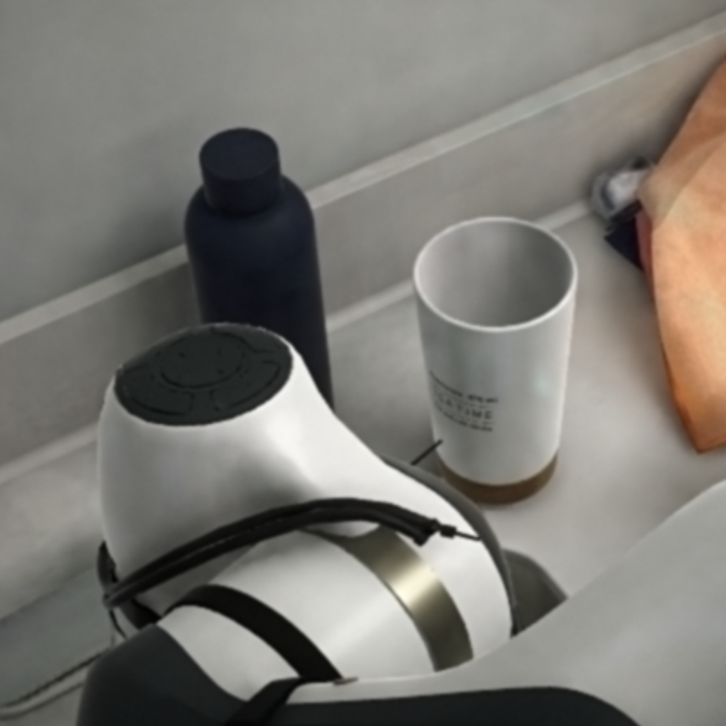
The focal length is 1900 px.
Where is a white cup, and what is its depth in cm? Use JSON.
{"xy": [495, 333], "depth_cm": 100.6}
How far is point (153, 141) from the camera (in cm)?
107.2
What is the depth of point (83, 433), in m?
1.166
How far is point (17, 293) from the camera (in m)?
1.085
